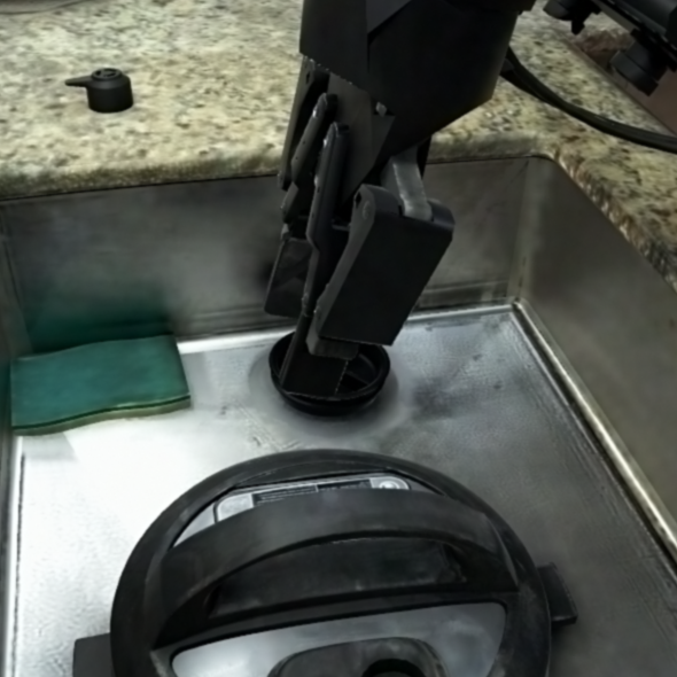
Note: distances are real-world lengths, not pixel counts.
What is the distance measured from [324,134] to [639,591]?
0.34 m

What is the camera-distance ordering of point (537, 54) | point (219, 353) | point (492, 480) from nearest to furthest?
point (492, 480), point (219, 353), point (537, 54)

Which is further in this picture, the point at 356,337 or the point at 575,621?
the point at 575,621

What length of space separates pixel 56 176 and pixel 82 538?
0.739 ft

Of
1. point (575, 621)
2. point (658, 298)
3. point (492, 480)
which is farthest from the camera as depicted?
point (492, 480)

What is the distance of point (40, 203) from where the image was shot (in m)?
0.61

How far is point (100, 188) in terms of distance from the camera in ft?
2.01

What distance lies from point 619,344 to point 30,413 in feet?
1.27

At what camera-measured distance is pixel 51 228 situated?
0.62m

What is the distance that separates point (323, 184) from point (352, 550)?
220 mm

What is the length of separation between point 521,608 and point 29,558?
0.28m

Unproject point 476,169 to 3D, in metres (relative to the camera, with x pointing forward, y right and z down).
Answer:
(0.666, 0.099, -0.121)

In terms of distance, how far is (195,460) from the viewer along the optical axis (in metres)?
0.61

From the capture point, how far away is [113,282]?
65.6 centimetres

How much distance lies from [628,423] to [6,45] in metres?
0.56

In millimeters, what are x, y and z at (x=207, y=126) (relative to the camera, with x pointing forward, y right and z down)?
(645, -90, -145)

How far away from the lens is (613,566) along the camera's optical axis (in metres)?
0.54

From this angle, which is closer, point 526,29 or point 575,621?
point 575,621

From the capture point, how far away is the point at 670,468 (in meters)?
0.56

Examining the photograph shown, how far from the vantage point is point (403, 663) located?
0.42 meters

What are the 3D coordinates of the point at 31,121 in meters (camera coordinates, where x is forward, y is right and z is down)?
(0.644, -0.209, -0.148)

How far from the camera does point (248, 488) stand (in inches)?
20.64

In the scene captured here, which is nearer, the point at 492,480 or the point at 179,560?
the point at 179,560
